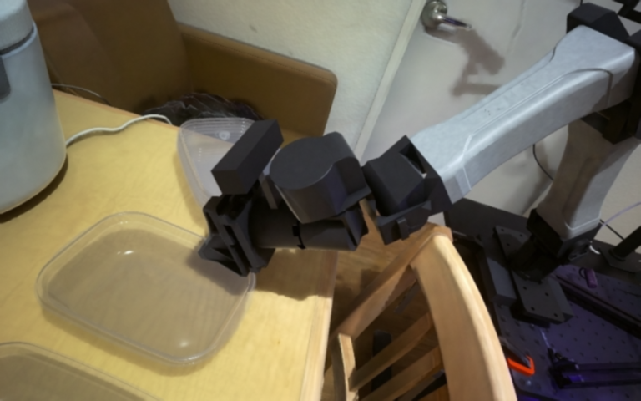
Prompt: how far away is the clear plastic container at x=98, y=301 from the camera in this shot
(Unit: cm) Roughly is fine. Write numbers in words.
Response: Forty centimetres

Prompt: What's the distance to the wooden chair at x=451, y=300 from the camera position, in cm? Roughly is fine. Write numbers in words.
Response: Forty-three centimetres

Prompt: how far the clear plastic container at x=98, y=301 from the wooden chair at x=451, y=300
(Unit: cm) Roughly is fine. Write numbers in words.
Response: Forty-one centimetres

